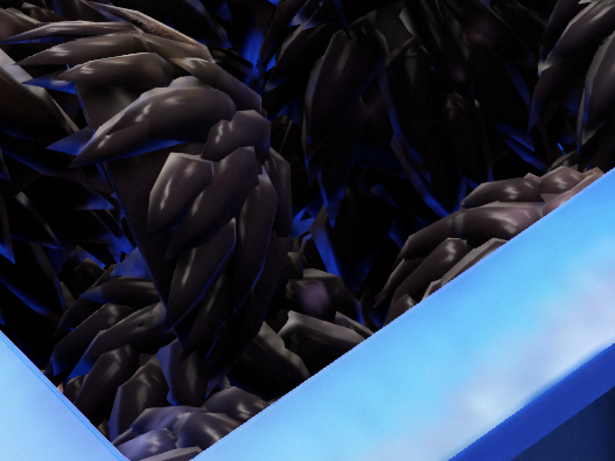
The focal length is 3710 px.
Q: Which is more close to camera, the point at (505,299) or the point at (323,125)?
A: The point at (505,299)
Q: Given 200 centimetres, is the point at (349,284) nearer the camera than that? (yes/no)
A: Yes
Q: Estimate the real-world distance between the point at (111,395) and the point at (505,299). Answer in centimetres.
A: 14.5 centimetres
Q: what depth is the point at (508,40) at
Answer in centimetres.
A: 66.1 centimetres
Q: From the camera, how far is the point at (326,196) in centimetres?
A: 67.0 centimetres
